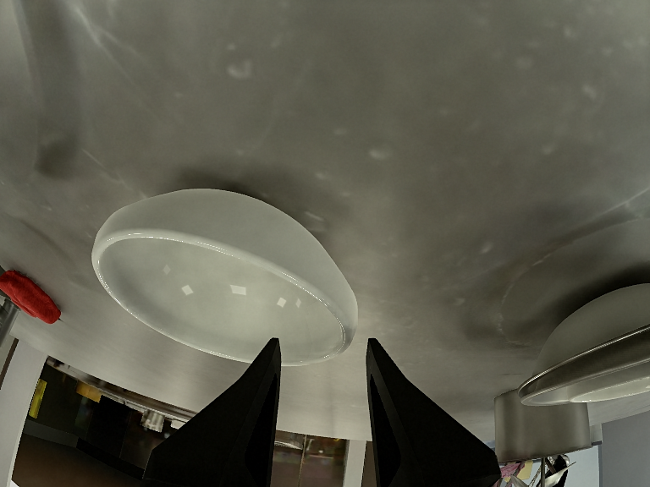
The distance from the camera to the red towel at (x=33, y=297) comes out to three hundred six millimetres.
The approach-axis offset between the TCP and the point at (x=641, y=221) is twelve millimetres.
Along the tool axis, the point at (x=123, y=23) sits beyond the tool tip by sixteen millimetres.
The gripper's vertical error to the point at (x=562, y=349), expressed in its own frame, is thirty-four millimetres down.
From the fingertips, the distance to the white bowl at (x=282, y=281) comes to fifty-seven millimetres.
